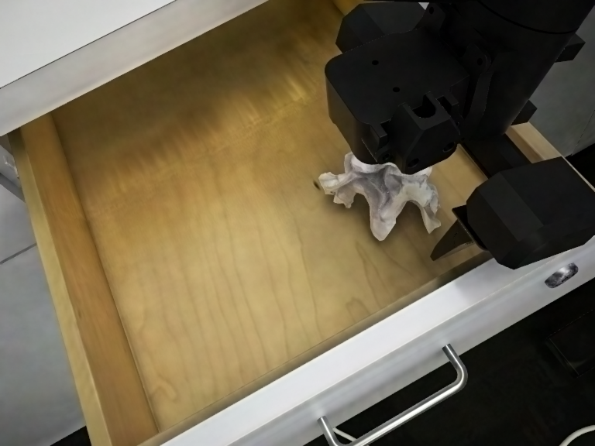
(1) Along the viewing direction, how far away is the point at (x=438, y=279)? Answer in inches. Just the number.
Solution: 12.9
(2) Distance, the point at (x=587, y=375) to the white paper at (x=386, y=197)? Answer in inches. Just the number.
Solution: 31.9
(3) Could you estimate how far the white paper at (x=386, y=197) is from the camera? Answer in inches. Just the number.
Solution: 16.4
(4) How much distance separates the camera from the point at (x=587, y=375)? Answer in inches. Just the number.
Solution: 38.8
